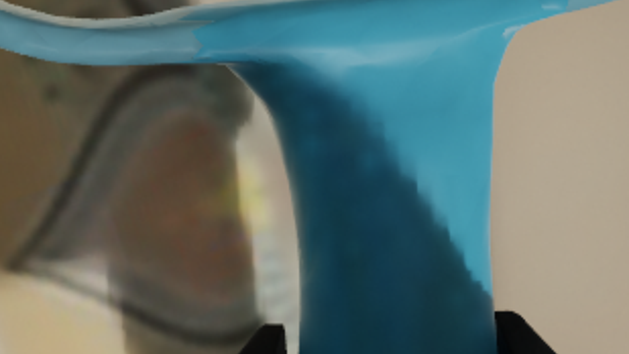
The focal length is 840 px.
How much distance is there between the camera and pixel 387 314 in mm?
87

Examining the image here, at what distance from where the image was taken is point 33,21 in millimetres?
74

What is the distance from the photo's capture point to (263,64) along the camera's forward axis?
8.0 centimetres

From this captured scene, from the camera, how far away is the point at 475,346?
9.2 centimetres

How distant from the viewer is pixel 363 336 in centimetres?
8.8

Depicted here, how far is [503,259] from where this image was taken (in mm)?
179

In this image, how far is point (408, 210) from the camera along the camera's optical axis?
84 millimetres

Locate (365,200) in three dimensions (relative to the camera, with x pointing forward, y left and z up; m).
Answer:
(0.083, -0.005, -0.002)

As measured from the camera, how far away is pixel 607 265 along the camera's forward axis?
186 millimetres

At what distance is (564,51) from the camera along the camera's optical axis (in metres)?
0.17
